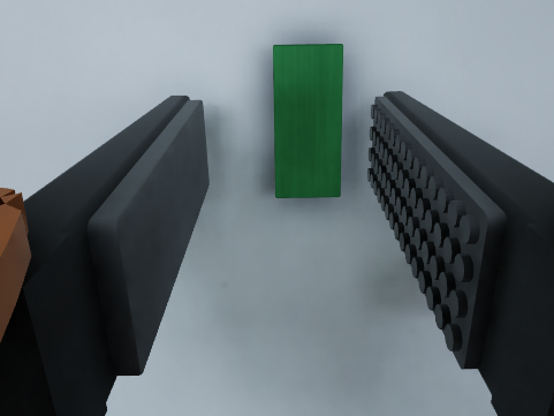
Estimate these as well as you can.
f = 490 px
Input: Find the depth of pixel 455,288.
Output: About 0.059 m.
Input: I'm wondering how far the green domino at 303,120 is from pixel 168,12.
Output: About 0.048 m.
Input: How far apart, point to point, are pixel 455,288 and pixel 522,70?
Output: About 0.106 m.
